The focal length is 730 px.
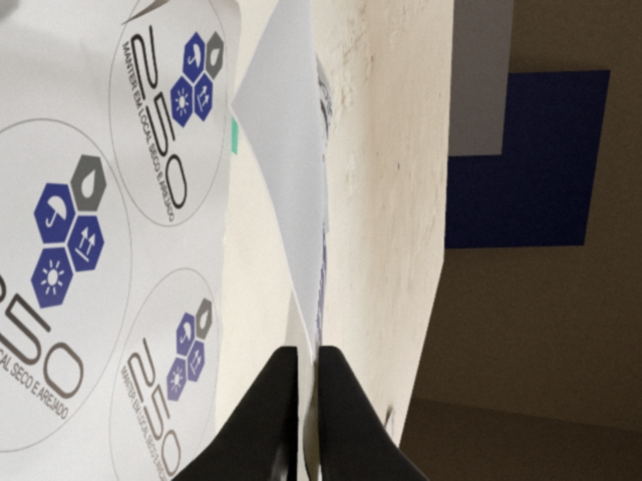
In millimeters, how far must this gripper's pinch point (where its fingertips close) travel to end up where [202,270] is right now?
296

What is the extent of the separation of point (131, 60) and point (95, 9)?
0.112 feet

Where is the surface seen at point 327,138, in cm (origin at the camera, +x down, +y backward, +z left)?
(-2.3, -16.8, -0.1)

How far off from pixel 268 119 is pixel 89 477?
0.966 ft

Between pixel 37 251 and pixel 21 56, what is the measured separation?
0.224 ft

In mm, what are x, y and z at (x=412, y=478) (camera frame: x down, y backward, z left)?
(24, -73, -9)

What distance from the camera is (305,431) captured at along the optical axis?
0.267ft

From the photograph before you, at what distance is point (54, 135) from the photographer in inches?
10.61

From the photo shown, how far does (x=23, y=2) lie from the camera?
0.24 m

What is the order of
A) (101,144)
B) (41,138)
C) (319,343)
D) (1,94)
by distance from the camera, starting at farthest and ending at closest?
(101,144), (41,138), (1,94), (319,343)

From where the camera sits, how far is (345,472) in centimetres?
7.4

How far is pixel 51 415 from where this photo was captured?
28.4 centimetres

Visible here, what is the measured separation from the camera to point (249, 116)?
0.179 ft

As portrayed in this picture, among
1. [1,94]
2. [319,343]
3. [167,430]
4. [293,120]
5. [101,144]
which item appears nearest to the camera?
[293,120]

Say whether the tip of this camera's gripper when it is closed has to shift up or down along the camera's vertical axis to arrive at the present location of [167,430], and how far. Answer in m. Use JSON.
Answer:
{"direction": "down", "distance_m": 0.077}

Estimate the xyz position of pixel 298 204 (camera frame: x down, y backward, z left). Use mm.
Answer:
(-3, -71, 2)

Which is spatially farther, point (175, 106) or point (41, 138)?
point (175, 106)

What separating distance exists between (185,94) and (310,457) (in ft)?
0.99

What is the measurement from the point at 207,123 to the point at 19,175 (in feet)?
0.50

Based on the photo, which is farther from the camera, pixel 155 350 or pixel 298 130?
pixel 155 350

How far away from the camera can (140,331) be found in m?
0.34

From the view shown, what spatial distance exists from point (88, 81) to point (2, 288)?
88mm

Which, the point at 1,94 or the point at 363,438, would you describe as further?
the point at 1,94

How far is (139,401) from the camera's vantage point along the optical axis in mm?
351

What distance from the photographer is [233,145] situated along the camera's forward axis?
1.420 ft

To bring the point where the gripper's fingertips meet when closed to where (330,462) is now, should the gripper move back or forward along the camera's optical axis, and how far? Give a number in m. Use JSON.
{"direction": "back", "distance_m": 0.041}

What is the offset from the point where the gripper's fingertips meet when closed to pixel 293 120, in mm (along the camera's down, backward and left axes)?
(-33, 47, 1)
